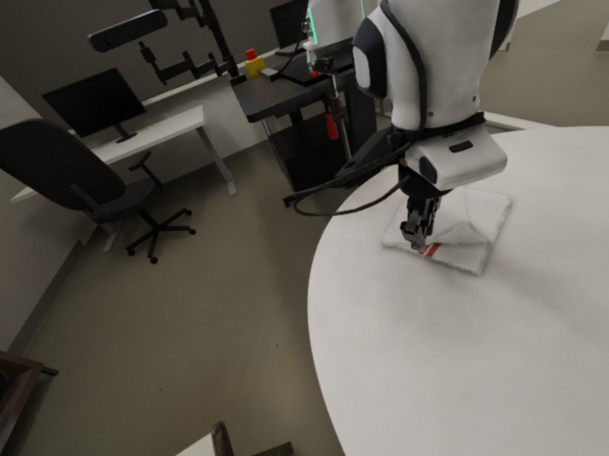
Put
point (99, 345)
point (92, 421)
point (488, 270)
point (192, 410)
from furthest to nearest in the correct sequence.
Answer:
point (99, 345) > point (92, 421) > point (192, 410) > point (488, 270)

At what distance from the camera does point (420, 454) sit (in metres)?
0.254

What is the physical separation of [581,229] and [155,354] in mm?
1740

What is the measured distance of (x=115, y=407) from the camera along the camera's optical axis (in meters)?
1.153

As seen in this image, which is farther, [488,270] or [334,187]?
[488,270]

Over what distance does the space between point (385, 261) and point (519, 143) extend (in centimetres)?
50.6

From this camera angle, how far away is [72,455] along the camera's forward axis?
105.3 cm

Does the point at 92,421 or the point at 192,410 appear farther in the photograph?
the point at 92,421

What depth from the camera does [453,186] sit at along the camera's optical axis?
22.9 centimetres

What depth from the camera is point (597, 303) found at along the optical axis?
30.5 cm

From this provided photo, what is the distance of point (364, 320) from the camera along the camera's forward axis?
37.8 cm

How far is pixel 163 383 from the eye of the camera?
1174 millimetres

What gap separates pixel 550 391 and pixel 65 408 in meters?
1.965

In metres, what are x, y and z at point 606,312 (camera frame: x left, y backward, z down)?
(-0.397, -0.296, 0.112)

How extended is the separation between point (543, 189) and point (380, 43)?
0.481 m

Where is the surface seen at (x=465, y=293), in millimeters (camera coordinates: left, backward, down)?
(-257, -364, 106)

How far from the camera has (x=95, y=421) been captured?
1.134 meters
